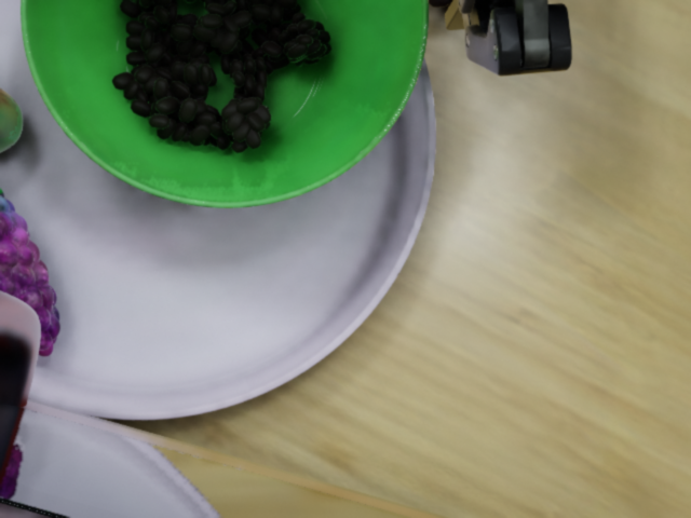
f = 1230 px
Taking 100 cm as the threshold, is pixel (344, 49) beyond it from the camera? True or false? -> false
Taking 90 cm as the threshold, is pixel (379, 15) beyond it from the camera? True or false? -> false
Taking 30 cm as the threshold, is pixel (542, 68) beyond it from the camera? True or false? -> true
Taking 110 cm as the threshold, is pixel (365, 381) beyond it from the camera? True or false? -> false
Taking 100 cm as the threshold, is pixel (1, 66) beyond it from the camera? True or false? -> false
